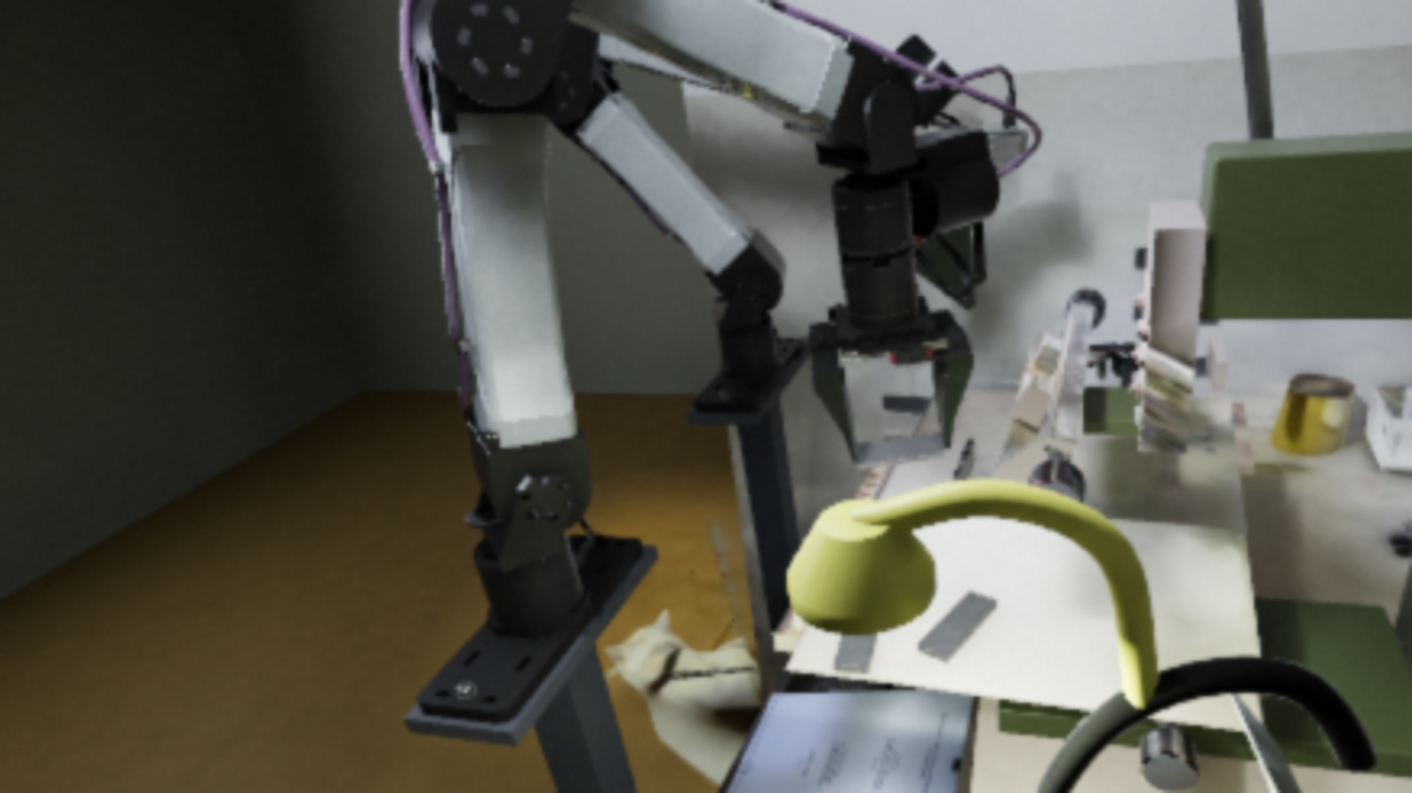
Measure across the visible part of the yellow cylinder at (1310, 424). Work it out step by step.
Actual span ≈ 10.1 cm
Edges: (1303, 457), (1322, 373)
Span in the image = √((1322 - 1303)² + (457 - 373)²) = 86 px
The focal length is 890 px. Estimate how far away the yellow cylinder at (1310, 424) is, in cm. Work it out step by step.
Depth = focal length · actual span / span in the image = 890 · 10.1 / 86 = 104.5 cm
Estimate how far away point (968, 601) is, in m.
0.635
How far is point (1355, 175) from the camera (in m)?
0.513
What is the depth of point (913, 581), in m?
0.227
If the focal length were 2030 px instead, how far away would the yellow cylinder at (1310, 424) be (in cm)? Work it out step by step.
Depth = focal length · actual span / span in the image = 2030 · 10.1 / 86 = 238.4 cm
